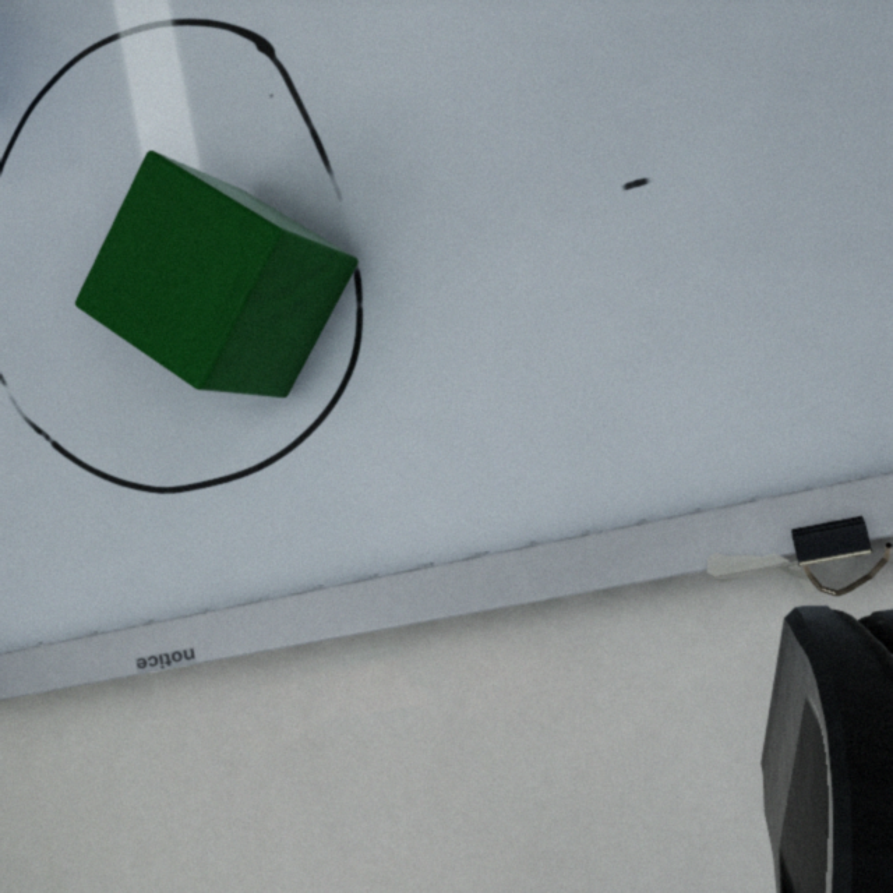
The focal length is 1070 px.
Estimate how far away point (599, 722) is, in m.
0.307
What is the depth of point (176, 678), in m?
0.357
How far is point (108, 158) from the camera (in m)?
0.352
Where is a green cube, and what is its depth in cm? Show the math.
Location: (212, 261)
Edge pixels: (108, 230), (316, 340)
Size in pixels = √((316 − 108)² + (340 − 230)²) = 235 px
Actual size ≈ 6.5 cm
Depth = focal length × actual size / size in pixels = 1070 × 6.5 / 235 = 29.6 cm
